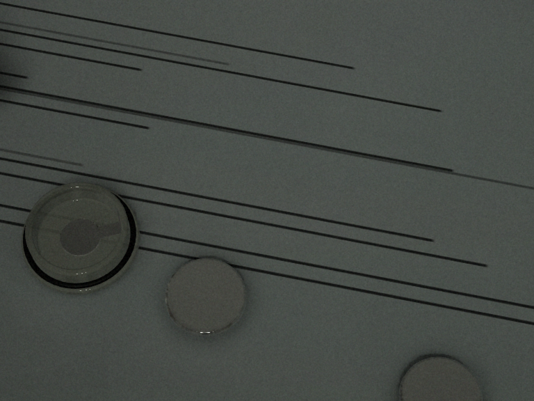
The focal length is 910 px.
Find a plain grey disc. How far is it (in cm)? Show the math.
Position in the image: (204, 294)
Endpoints: (165, 297), (245, 297)
Span in pixels = 245 - 165 = 80 px
Actual span ≈ 2.0 cm
Distance = focal length · actual span / span in pixels = 910 · 2.0 / 80 = 22.8 cm
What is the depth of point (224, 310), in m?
0.223
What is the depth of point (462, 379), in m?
0.219
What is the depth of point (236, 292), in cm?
22.5
